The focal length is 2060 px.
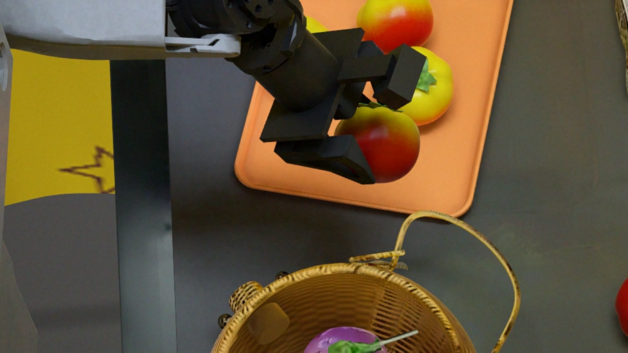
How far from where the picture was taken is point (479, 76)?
1936 mm

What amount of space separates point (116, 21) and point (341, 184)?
42.3 centimetres

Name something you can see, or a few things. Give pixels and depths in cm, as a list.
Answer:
- green toy (363, 347): 172.9 cm

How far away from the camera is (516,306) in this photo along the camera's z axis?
1712 mm

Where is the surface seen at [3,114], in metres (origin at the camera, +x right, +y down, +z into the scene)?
(-0.204, -0.041, 1.354)

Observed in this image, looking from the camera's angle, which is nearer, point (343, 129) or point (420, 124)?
point (343, 129)

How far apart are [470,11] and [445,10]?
2.4 centimetres

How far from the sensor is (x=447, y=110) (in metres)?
1.922

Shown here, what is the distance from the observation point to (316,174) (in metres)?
1.898

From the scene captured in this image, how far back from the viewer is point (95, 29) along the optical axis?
1523 mm

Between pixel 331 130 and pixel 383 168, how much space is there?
0.247 m

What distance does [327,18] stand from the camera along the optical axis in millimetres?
1973

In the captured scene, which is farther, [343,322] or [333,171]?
[343,322]

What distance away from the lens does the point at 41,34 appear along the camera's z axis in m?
1.522

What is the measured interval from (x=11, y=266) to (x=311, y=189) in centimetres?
32.1

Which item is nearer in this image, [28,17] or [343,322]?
[28,17]

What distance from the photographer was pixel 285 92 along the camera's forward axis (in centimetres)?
161.6

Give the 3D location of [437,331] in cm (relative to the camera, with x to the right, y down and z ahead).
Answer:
(10.6, 13.3, 177.3)
